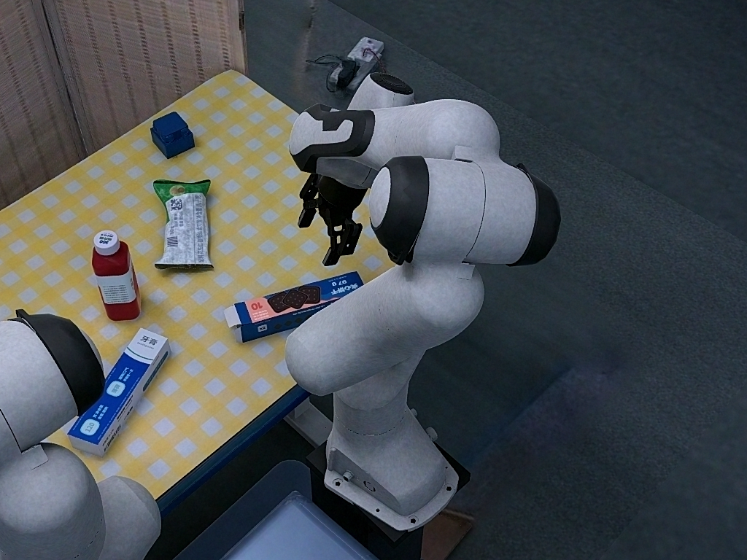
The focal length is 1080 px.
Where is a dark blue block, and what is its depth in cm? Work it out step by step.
Pixel: (170, 129)
Edges: (162, 116), (180, 153)
Size in the image = √((180 - 162)² + (153 - 116)²) = 41 px
True size ≈ 8.2 cm
Depth = focal length × true size / size in the image = 1080 × 8.2 / 41 = 216.0 cm
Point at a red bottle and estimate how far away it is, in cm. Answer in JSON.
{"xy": [128, 307], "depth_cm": 189.8}
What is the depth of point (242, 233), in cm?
206.2
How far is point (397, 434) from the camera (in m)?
1.63
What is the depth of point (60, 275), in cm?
199.2
